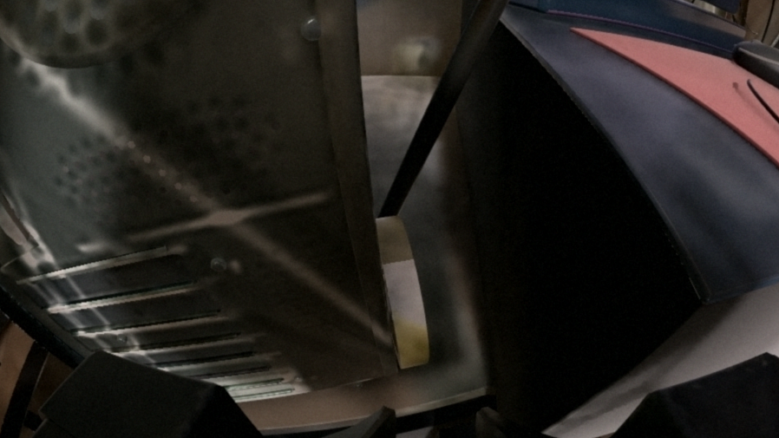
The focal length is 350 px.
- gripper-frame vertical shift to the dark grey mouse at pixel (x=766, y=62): Up 17 cm.
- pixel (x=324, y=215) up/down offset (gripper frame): Up 7 cm.
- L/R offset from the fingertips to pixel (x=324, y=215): Left 3 cm.
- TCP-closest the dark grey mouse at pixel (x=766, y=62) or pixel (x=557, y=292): Pixel (x=557, y=292).
